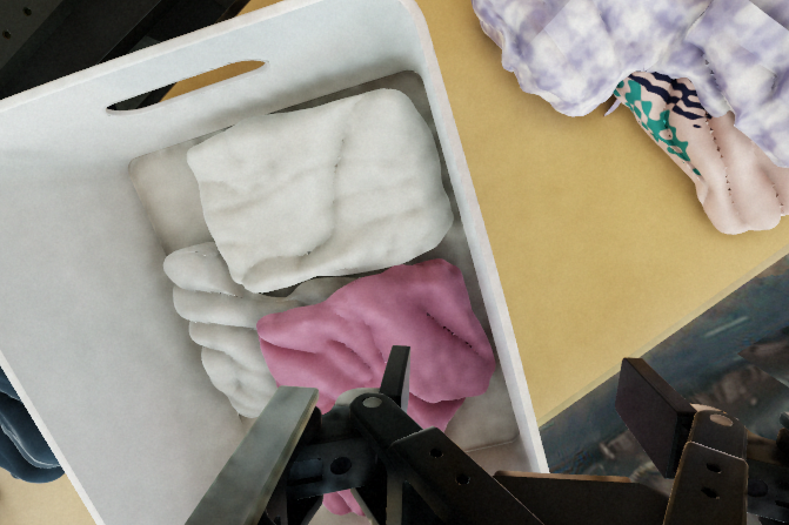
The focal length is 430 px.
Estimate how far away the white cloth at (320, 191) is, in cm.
31.6
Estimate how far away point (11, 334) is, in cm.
25.4
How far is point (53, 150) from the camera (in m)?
0.289
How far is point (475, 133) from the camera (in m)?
0.359
